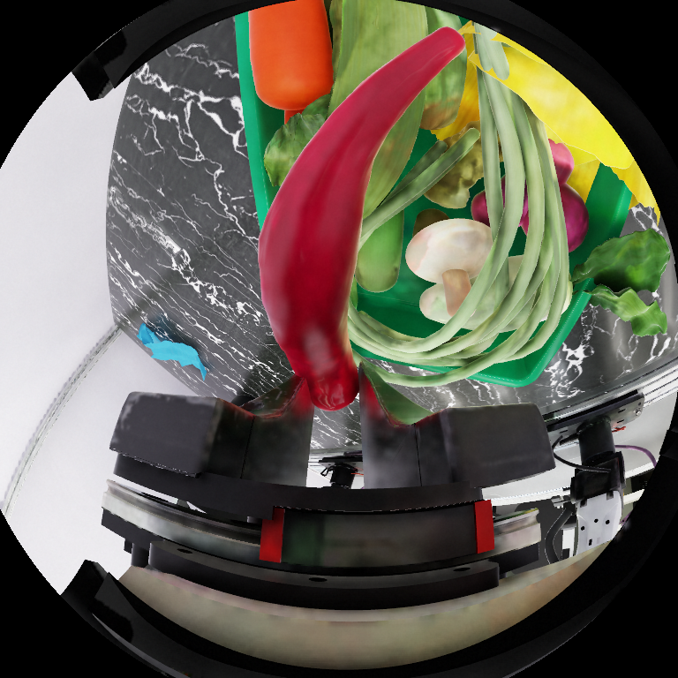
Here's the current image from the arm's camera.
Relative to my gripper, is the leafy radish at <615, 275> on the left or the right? right
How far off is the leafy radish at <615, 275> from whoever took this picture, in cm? 9.5 cm
